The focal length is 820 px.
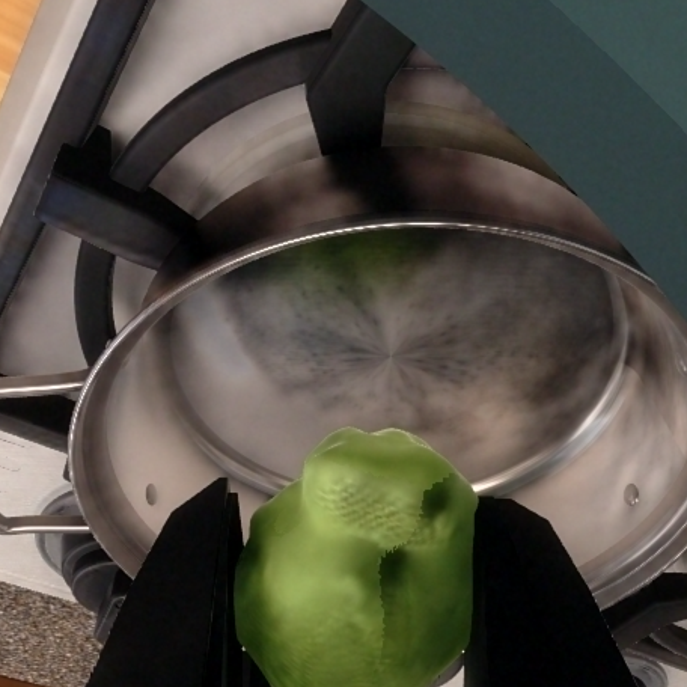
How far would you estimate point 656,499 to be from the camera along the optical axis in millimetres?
139

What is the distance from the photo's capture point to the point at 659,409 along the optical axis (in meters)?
0.14

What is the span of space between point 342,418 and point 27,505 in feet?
0.32

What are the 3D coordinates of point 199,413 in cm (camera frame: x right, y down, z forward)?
(-2.7, 1.3, 15.5)

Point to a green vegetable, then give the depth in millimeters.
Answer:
(351,534), 100 millimeters

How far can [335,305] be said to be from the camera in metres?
0.14

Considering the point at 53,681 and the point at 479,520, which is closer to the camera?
the point at 479,520

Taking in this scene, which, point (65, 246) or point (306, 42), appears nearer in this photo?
point (306, 42)

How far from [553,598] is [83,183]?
88 mm

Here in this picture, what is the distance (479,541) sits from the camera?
105 mm

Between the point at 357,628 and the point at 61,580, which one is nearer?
the point at 357,628

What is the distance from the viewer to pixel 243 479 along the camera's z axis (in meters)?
0.17

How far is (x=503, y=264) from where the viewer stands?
0.13 m

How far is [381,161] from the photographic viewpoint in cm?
11.0

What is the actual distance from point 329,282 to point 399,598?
0.05 m

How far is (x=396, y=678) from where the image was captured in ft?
0.33

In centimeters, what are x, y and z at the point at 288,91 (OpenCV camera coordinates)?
(-0.9, -4.2, 13.3)

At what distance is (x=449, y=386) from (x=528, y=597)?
57 mm
